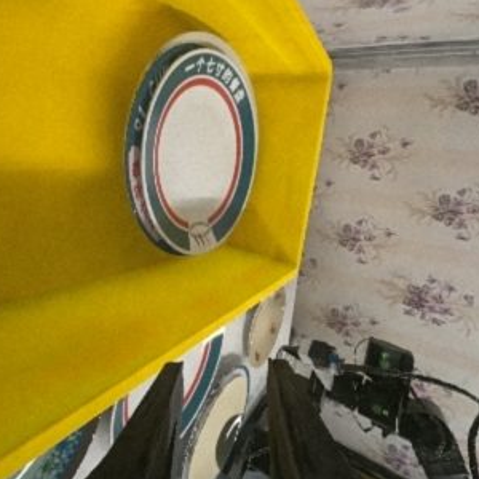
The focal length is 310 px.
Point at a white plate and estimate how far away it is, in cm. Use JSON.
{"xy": [197, 134], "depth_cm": 28.3}
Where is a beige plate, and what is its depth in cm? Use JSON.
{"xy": [267, 308], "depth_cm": 58.6}
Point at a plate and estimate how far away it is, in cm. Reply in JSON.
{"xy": [192, 37], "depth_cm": 24.3}
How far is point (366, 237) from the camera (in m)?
0.756
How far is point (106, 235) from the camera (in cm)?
23.7
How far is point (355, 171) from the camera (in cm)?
74.1
